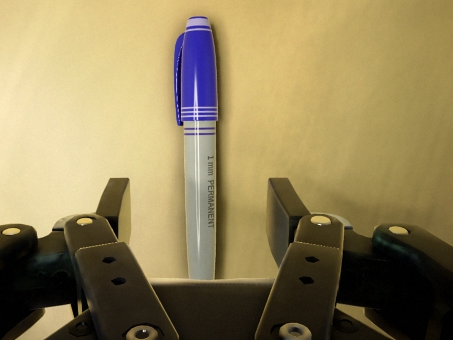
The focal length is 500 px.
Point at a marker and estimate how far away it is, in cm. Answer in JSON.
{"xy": [205, 202], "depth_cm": 24.2}
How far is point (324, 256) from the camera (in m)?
0.108
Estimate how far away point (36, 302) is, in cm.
13.1
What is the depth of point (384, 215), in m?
0.258
